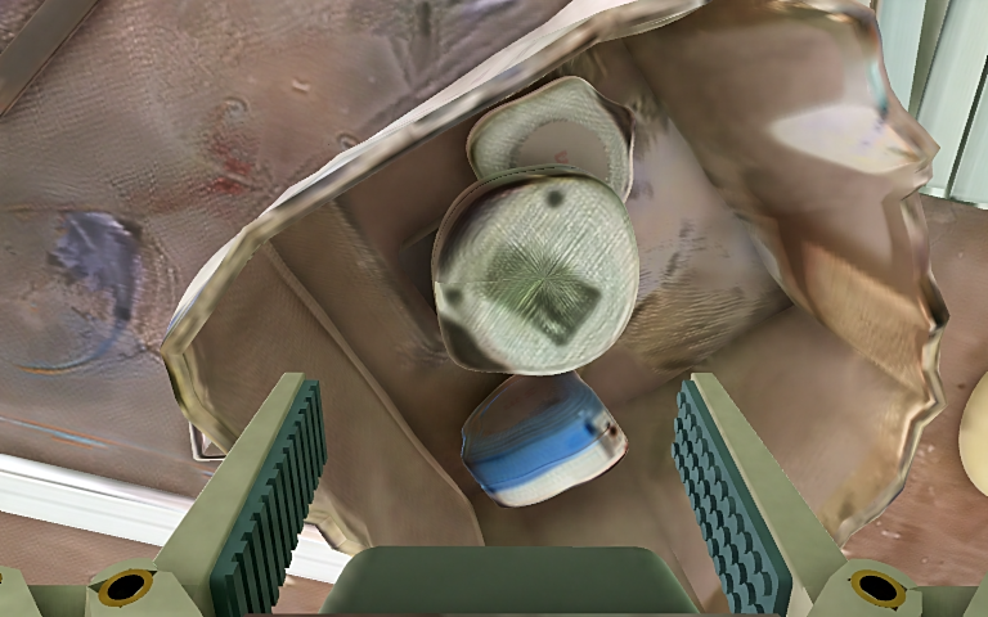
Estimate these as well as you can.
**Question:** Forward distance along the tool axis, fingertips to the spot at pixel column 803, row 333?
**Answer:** around 11.5 cm

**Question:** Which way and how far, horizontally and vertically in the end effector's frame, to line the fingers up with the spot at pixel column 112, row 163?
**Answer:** left by 14.4 cm, up by 2.0 cm

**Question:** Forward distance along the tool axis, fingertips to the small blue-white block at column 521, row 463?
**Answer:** around 7.4 cm

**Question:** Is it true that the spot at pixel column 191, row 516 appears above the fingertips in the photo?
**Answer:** no

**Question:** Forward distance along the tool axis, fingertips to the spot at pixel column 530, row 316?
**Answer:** around 7.5 cm

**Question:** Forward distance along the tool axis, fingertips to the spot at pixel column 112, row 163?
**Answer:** around 13.2 cm

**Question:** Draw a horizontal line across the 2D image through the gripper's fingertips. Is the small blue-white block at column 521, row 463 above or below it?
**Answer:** below

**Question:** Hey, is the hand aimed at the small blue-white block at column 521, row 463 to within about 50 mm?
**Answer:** no

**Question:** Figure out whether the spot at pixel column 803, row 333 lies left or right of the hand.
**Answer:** right

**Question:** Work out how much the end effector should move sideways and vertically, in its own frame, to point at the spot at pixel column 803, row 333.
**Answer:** right by 11.9 cm, down by 4.2 cm

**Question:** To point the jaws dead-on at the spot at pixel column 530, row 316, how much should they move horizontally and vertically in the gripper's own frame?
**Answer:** right by 1.1 cm, down by 1.7 cm

